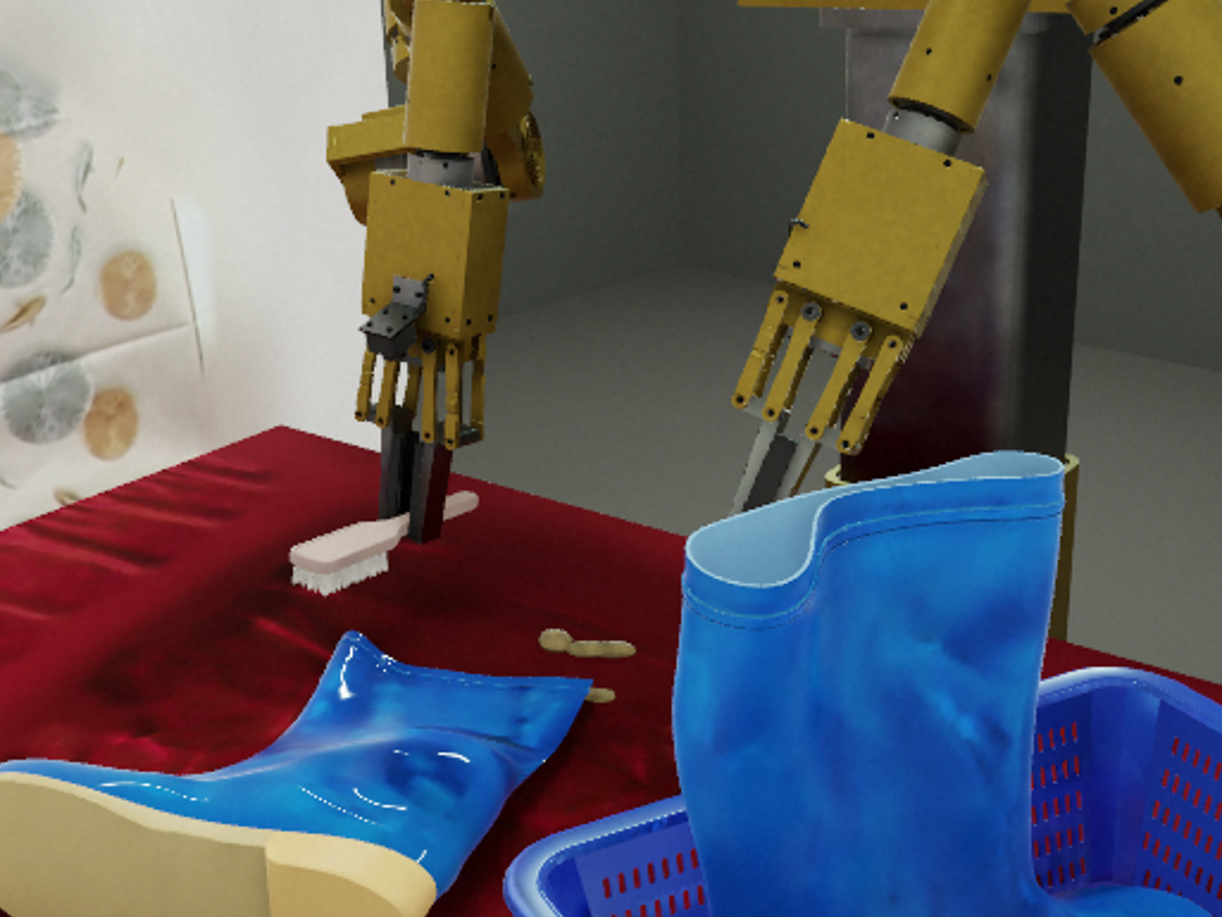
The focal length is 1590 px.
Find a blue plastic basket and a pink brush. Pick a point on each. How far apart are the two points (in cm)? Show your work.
Blue plastic basket: at (1125, 758), depth ≈ 76.1 cm
Pink brush: at (344, 553), depth ≈ 99.6 cm
Difference in the image plane ≈ 41.1 cm
Depth difference = 99.6 - 76.1 = 23.5 cm
Total distance = sqrt(difference in the image plane^2 + depth difference^2) = sqrt(41.1^2 + 23.5^2) = 47.3 cm
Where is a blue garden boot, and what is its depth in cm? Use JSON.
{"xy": [794, 744], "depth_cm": 55.8}
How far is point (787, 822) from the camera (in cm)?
56.7
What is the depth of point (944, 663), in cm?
59.2
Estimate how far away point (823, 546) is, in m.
0.558
